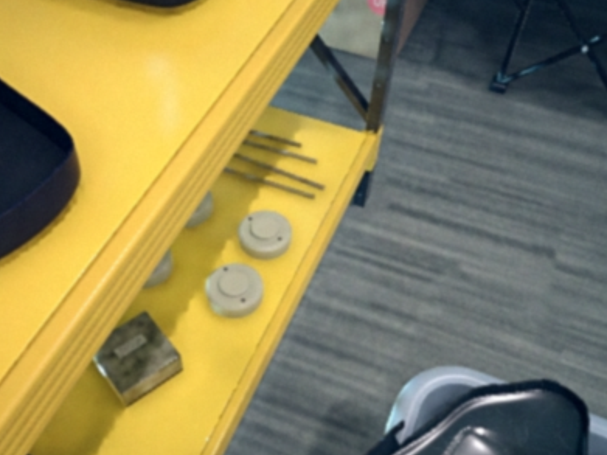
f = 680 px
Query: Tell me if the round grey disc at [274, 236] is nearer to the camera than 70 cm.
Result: no
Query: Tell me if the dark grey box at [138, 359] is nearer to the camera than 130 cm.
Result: yes
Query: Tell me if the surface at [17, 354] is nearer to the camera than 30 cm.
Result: no
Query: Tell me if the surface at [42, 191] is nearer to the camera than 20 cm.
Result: no
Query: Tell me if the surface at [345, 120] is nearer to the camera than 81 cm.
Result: no
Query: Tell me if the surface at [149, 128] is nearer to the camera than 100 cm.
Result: yes
